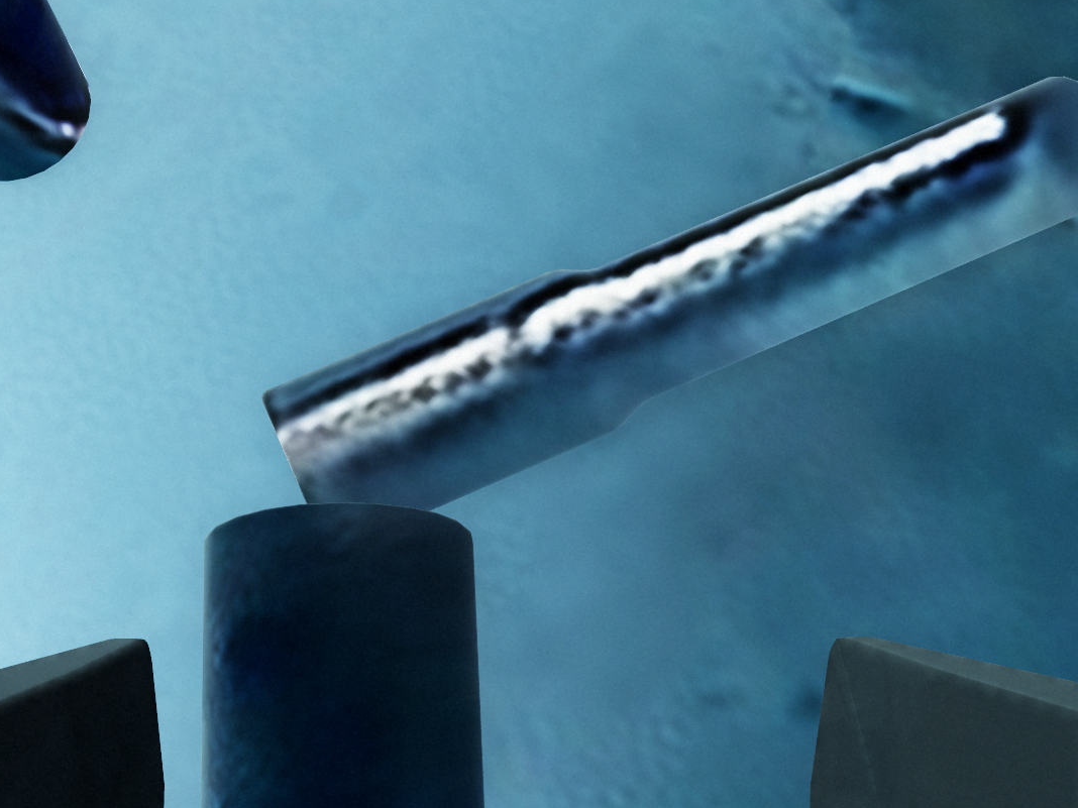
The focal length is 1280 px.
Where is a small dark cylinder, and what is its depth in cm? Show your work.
Pixel: (327, 649)
Opposite edges: (202, 710), (480, 700)
Size in pixels = √((480 - 202)² + (710 - 700)²) = 278 px
Physical size ≈ 2.3 cm
Distance = focal length · physical size / size in pixels = 1280 · 2.3 / 278 = 10.6 cm
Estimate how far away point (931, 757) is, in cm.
7.0
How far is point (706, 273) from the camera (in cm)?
11.7
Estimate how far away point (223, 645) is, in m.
0.104
